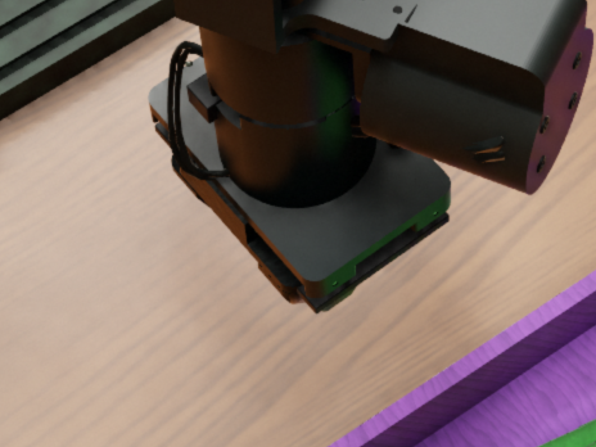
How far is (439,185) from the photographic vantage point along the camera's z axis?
88.8 cm

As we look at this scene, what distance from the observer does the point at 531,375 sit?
43.12 inches

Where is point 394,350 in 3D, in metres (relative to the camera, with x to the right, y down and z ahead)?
(0.043, 0.056, 1.108)

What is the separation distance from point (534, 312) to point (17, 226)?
0.243 metres

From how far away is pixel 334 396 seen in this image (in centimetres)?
109.7

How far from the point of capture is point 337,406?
3.590ft

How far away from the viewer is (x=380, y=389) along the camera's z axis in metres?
1.098

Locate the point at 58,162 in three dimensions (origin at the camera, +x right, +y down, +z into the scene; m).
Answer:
(-0.111, -0.028, 1.161)

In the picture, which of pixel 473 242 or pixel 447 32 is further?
pixel 473 242

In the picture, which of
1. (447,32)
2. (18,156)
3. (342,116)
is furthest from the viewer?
(18,156)

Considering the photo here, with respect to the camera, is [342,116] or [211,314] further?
[211,314]

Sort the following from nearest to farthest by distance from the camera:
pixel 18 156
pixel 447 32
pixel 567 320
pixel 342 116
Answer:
1. pixel 447 32
2. pixel 342 116
3. pixel 567 320
4. pixel 18 156

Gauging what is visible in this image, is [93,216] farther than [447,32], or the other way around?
[93,216]

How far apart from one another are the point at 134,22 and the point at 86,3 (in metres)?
0.024

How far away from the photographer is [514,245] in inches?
44.66

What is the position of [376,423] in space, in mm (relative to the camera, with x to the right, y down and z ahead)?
(33, 83, 1046)

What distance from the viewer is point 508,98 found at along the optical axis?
0.781 meters

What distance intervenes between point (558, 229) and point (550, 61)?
0.376 metres

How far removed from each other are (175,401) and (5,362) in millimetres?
78

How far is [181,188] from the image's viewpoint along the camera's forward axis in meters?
1.153

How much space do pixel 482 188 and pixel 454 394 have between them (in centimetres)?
12.6

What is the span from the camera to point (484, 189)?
1150mm

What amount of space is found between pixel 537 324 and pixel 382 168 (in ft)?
0.655
